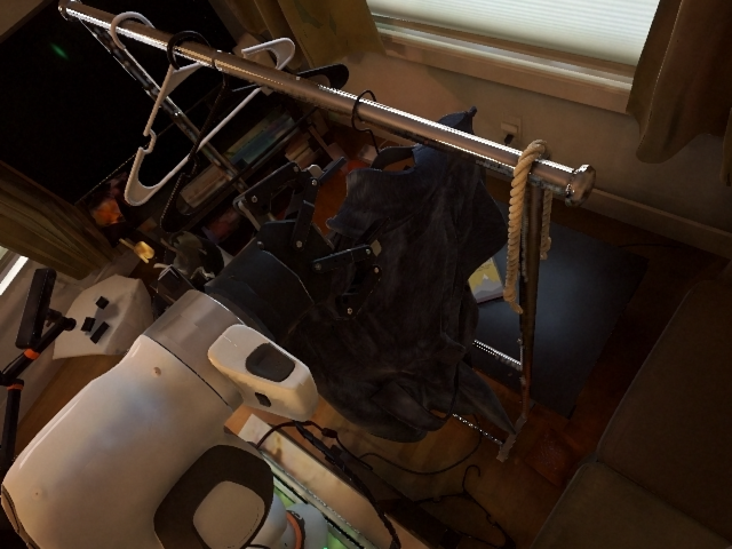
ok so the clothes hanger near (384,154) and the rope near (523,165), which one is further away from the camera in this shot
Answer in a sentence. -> Of the clothes hanger near (384,154) and the rope near (523,165), the camera is farther from the clothes hanger.
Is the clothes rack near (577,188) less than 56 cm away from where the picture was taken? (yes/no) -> yes
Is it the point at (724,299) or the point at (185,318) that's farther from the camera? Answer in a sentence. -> Between the point at (724,299) and the point at (185,318), the more distant from the lens is the point at (724,299).
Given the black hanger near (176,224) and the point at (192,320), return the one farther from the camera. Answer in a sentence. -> Ranking the black hanger near (176,224) and the point at (192,320) by depth, the farther comes out as the black hanger near (176,224).
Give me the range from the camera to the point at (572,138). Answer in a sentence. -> The distance between the lens and the point at (572,138) is 182.6 cm.
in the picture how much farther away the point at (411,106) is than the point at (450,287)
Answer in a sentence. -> The offset in depth of the point at (411,106) relative to the point at (450,287) is 140.2 cm.
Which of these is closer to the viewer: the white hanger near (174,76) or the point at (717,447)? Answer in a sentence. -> Between the white hanger near (174,76) and the point at (717,447), the one more in the foreground is the white hanger near (174,76).
